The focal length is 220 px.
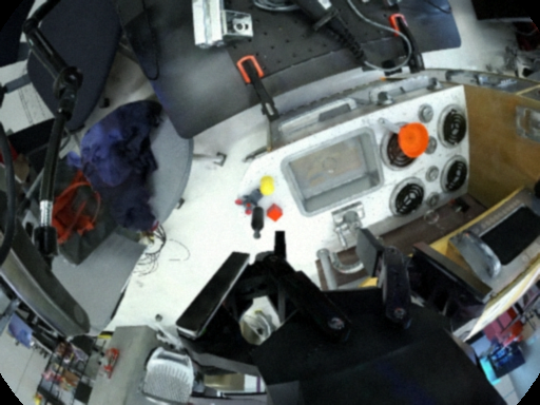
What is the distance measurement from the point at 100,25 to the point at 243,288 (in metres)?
0.71

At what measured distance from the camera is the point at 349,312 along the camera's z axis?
0.254 ft

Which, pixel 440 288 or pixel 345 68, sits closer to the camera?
pixel 440 288

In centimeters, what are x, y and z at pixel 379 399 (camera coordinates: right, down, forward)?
(2.1, 3.9, 2.7)

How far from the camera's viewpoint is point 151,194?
2.204 ft

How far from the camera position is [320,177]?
2.026 ft

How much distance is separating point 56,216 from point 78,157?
0.801 ft

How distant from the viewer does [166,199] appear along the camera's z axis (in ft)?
2.22

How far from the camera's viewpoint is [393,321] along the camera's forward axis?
6.2 cm

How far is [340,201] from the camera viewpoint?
0.58 meters

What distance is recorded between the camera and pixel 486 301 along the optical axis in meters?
0.06

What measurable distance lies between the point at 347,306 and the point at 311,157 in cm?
53.9

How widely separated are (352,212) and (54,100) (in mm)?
1005

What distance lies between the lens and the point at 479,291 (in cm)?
6.1

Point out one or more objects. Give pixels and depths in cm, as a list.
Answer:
- blue shirt (114, 165): 55.8 cm
- navy cloth (123, 199): 60.8 cm
- gray plush mouse (253, 200): 56.1 cm
- sink basin (321, 190): 63.8 cm

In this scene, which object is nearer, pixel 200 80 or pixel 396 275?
pixel 396 275

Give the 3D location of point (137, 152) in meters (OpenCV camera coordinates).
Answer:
(-0.404, -0.153, 0.577)

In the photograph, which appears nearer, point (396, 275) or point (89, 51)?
point (396, 275)
